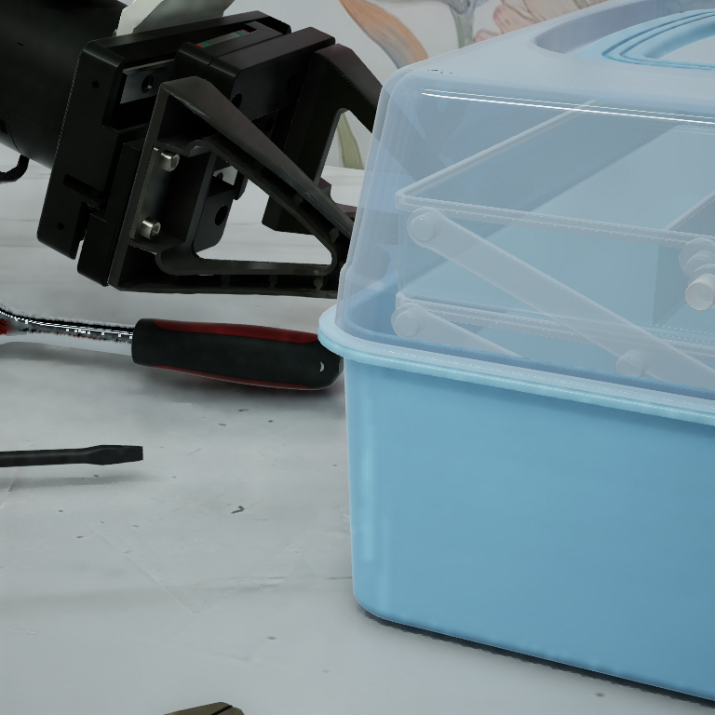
The camera sees the surface at 407,461 at a depth of 37.5 centimeters.
A string stretched from the surface at 7,397 to the surface at 169,103 would measure 12.3 centimeters.
From the camera's viewpoint, the closer of the surface at 387,457 and the surface at 197,451 is the surface at 387,457.
Measured from the camera, the surface at 678,647 is 35.9 centimeters away.
